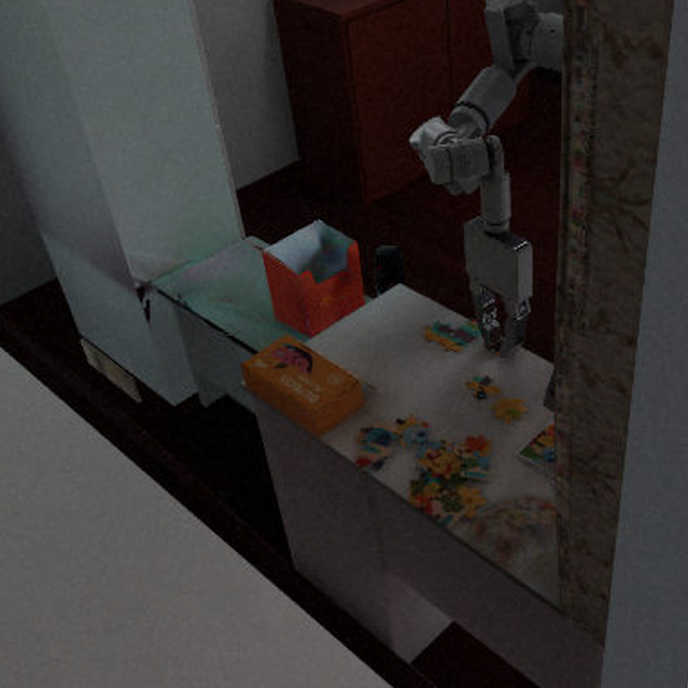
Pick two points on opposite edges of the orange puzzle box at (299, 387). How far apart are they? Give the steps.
Real size ≈ 13.8 cm
Edges: (282, 413), (322, 355)
Apparent size = √((322 - 282)² + (413 - 355)²) = 70 px
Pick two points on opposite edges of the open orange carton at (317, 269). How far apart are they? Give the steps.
Real size ≈ 25.6 cm
Edges: (269, 290), (359, 253)
Apparent size = √((359 - 269)² + (290 - 253)²) = 97 px
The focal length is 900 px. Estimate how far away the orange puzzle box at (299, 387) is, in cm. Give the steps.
Distance from the camera = focal length × real size / apparent size = 900 × 13.8 / 70 = 177.4 cm
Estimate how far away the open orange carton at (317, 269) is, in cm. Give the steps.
Distance from the camera = focal length × real size / apparent size = 900 × 25.6 / 97 = 237.5 cm
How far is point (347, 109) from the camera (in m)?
3.529
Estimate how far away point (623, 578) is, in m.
1.121
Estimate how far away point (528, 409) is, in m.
1.755
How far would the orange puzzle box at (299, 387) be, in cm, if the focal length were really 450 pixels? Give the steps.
Distance from the camera = focal length × real size / apparent size = 450 × 13.8 / 70 = 88.7 cm
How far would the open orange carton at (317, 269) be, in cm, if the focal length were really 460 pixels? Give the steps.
Distance from the camera = focal length × real size / apparent size = 460 × 25.6 / 97 = 121.4 cm
